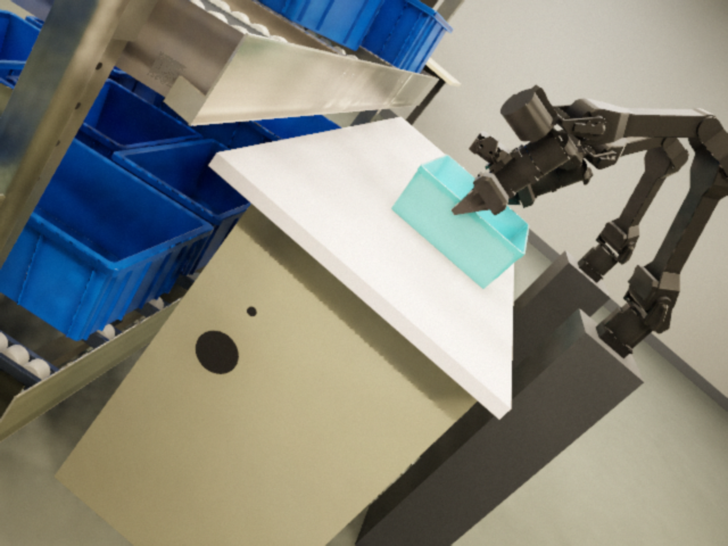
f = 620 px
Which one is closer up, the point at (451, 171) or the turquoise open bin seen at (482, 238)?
the turquoise open bin seen at (482, 238)
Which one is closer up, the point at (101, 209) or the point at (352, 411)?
the point at (352, 411)
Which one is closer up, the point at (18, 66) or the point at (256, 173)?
the point at (256, 173)
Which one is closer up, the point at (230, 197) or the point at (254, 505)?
the point at (254, 505)
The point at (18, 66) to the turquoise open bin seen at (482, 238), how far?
1.010 m
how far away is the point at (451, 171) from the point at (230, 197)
0.547 m
